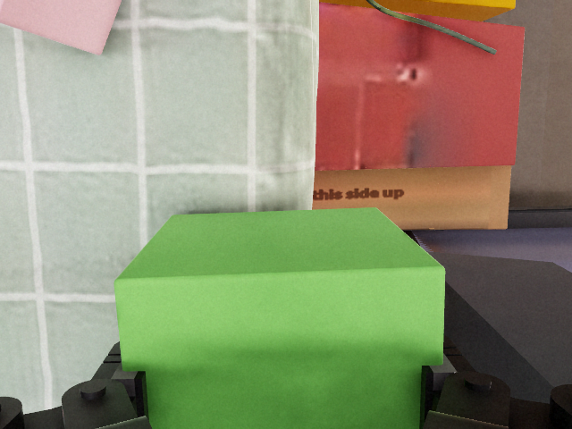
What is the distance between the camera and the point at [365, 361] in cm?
11.7 cm
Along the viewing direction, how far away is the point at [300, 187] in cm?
19.7 cm
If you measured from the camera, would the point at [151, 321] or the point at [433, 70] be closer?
The point at [151, 321]
